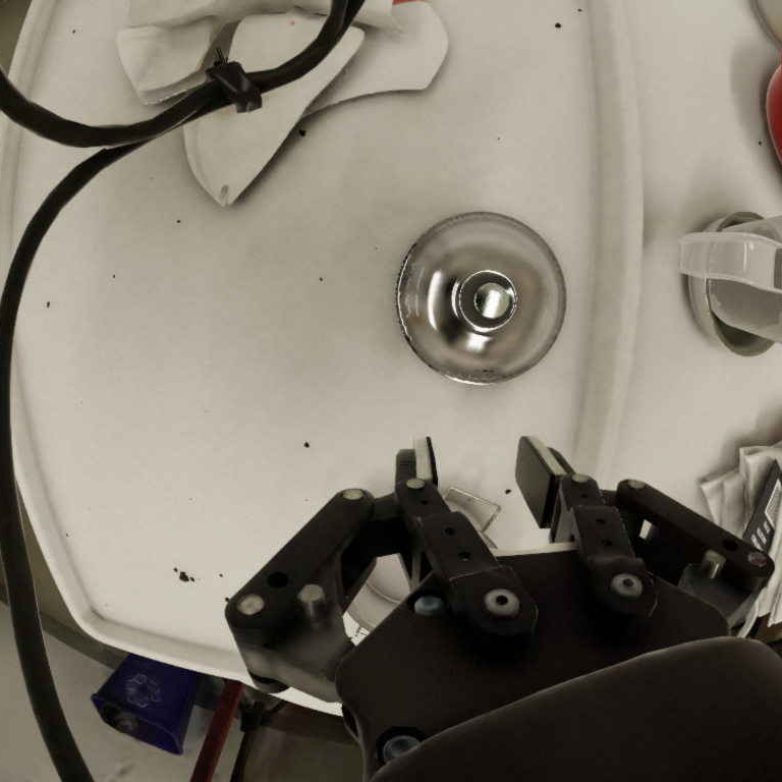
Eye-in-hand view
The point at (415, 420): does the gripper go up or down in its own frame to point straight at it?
down

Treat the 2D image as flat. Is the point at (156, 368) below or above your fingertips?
above

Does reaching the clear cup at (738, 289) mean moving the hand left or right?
right

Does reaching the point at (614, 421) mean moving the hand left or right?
right

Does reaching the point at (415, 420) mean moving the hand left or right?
left

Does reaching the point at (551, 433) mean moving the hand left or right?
right

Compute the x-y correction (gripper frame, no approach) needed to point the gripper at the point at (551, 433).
right by 62 millimetres / down by 20 millimetres

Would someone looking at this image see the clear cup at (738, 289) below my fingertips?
no

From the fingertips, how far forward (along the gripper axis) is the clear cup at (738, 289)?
30 millimetres

